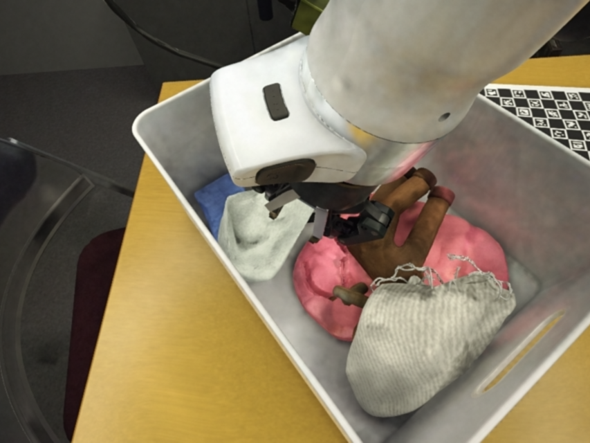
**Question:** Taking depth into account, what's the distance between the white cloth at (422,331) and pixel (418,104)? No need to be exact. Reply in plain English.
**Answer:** The straight-line distance between the white cloth at (422,331) and pixel (418,104) is 20 centimeters.

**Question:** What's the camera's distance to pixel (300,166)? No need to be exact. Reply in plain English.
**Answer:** Pixel (300,166) sits 18 centimeters from the camera.

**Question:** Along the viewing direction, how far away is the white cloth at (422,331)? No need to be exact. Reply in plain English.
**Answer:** From the viewpoint of this photo, the white cloth at (422,331) is 28 centimeters away.

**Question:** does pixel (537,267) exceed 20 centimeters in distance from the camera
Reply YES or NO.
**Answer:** YES

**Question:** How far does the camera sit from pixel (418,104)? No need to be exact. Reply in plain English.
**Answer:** By my estimate, pixel (418,104) is 14 centimeters from the camera.

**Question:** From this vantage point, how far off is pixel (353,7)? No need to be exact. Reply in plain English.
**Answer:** Looking through the camera, pixel (353,7) is about 12 centimeters away.

